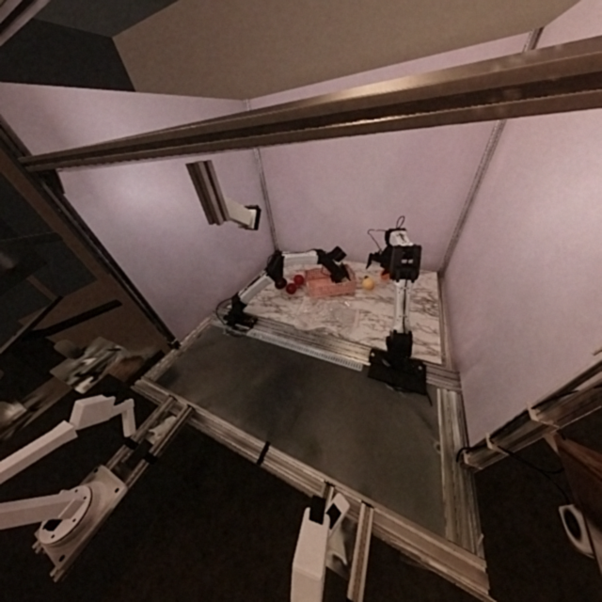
The pink plastic basket located at (x=326, y=283) vs the clear plastic bag located at (x=346, y=321): is the first one nearer the camera? Answer in JSON. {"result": false}
What depth does the camera see the spot at pixel (x=531, y=562) at (inches)? Roughly is fine. Answer in JSON. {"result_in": 34}
The spot at pixel (x=213, y=134) further away than the spot at pixel (x=280, y=473)? Answer in JSON. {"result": false}
In terms of depth, which comes first from the camera: the spot at pixel (x=347, y=514) or the spot at pixel (x=222, y=353)? Answer in JSON. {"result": "spot at pixel (x=347, y=514)"}
